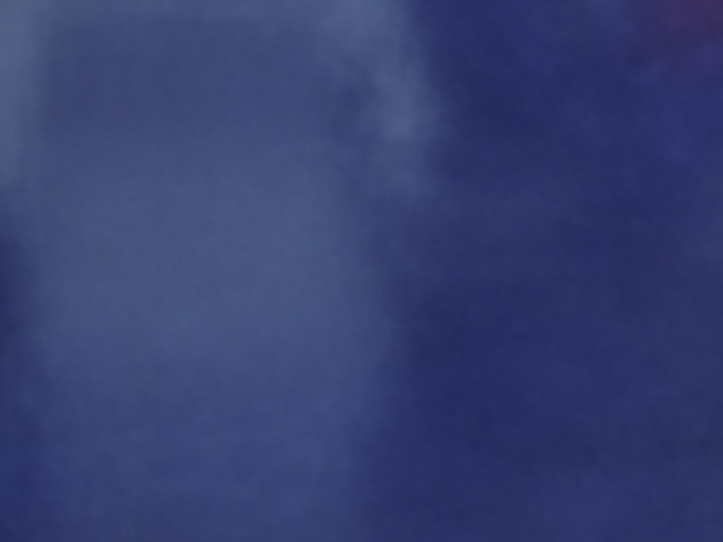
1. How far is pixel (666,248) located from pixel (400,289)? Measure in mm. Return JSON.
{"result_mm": 31}
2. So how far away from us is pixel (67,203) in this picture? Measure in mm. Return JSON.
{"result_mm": 191}
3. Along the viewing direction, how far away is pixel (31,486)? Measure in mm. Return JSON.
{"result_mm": 161}
